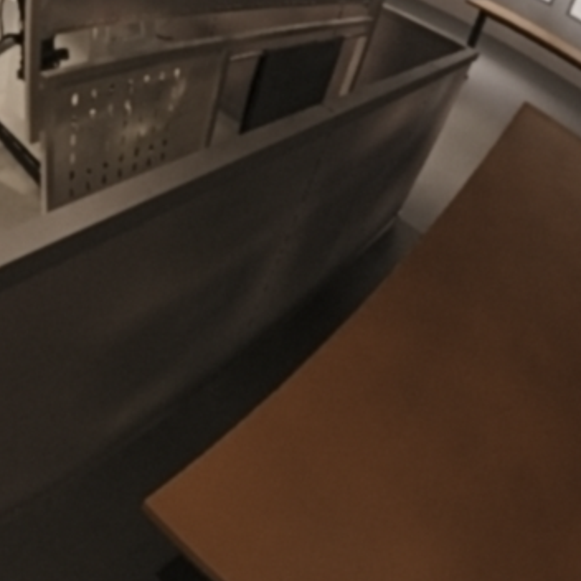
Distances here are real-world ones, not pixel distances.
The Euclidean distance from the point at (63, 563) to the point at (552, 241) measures 1.097 metres.
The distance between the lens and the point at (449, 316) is 0.546 metres.
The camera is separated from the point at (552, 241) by 0.747 metres.
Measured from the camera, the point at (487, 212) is 0.738 metres away.
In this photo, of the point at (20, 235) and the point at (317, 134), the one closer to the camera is the point at (20, 235).
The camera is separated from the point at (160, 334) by 0.726 metres.
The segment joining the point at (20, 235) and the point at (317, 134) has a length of 0.466 metres.
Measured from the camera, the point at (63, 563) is 0.810 metres away.
